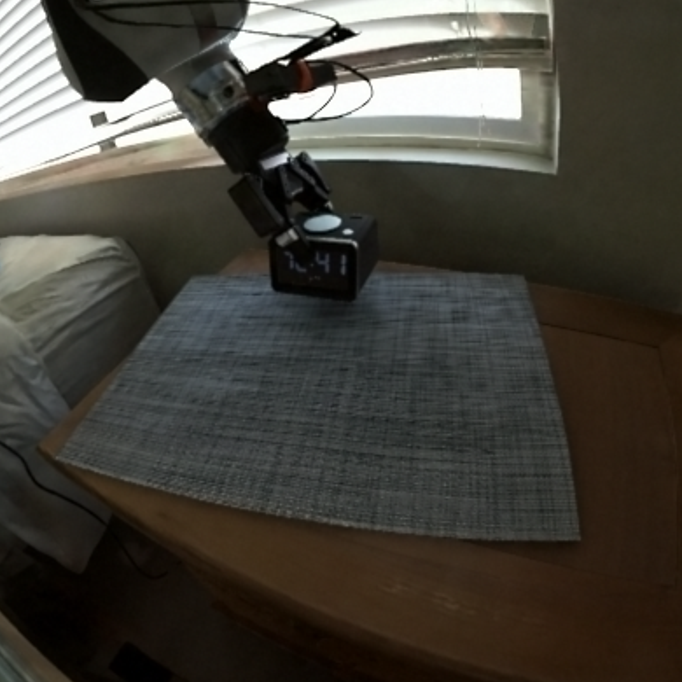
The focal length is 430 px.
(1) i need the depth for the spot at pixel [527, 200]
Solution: 49.9 cm
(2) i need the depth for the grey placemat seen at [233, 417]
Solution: 36.5 cm
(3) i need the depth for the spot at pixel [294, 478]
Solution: 30.9 cm
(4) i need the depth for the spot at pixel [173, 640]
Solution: 70.4 cm
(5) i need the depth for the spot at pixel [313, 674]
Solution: 65.8 cm
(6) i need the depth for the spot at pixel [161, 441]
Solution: 34.4 cm
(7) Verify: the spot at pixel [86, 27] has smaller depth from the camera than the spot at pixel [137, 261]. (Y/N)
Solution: Y
